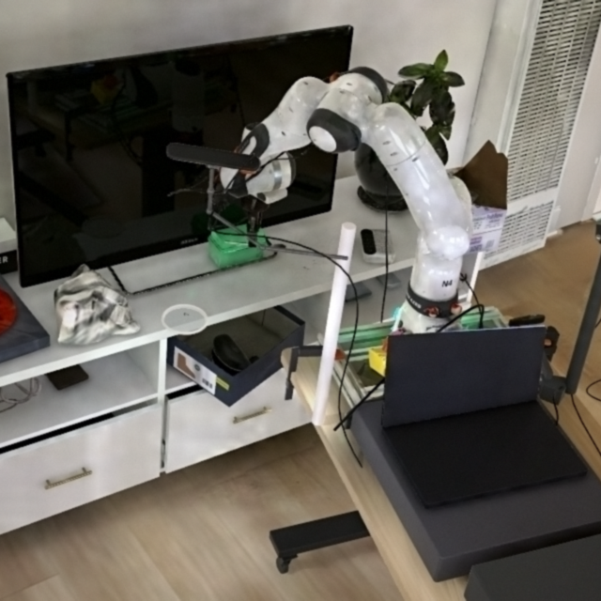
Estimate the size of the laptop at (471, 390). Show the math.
Actual size ≈ 34.6 cm
Edges: (459, 330), (493, 494)
Size in pixels = √((493 − 459)² + (494 − 330)²) = 167 px
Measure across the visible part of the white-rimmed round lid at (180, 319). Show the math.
Actual size ≈ 11.8 cm
Edges: (161, 319), (208, 319)
Size in pixels = 208 − 161 = 47 px
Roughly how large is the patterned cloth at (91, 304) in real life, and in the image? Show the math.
Actual size ≈ 19.7 cm
Edges: (82, 263), (100, 339)
Size in pixels = √((100 − 82)² + (339 − 263)²) = 78 px
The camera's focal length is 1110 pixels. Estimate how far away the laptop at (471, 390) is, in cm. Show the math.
Distance = focal length × actual size / size in pixels = 1110 × 34.6 / 167 = 230.0 cm
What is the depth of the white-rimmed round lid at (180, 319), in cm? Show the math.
Distance = focal length × actual size / size in pixels = 1110 × 11.8 / 47 = 278.7 cm
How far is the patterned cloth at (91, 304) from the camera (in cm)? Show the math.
Distance = focal length × actual size / size in pixels = 1110 × 19.7 / 78 = 280.3 cm
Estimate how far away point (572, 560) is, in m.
2.120
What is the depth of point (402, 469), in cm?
226.6
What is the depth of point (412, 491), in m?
2.224
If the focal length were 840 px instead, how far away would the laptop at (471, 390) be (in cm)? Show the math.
Distance = focal length × actual size / size in pixels = 840 × 34.6 / 167 = 174.0 cm
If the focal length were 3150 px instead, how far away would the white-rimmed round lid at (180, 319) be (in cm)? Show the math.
Distance = focal length × actual size / size in pixels = 3150 × 11.8 / 47 = 790.9 cm
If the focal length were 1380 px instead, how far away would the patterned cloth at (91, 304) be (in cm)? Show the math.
Distance = focal length × actual size / size in pixels = 1380 × 19.7 / 78 = 348.5 cm
